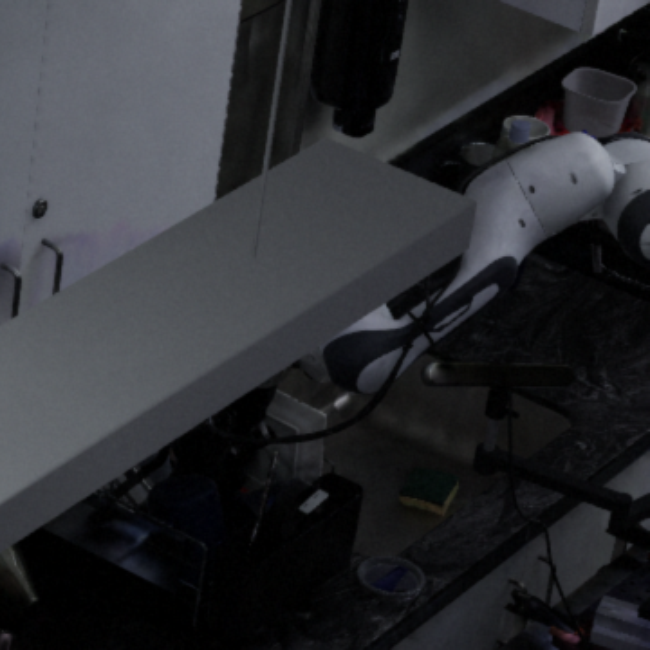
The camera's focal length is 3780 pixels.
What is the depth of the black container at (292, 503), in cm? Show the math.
Physical span ≈ 7.5 cm
Opposite edges: (270, 528), (310, 485)
Apparent span = √((310 − 270)² + (528 − 485)²) = 59 px
Depth = focal length × physical span / apparent span = 3780 × 7.5 / 59 = 480.5 cm
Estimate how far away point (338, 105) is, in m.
5.43
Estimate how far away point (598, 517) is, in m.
5.37
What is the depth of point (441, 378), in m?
4.41
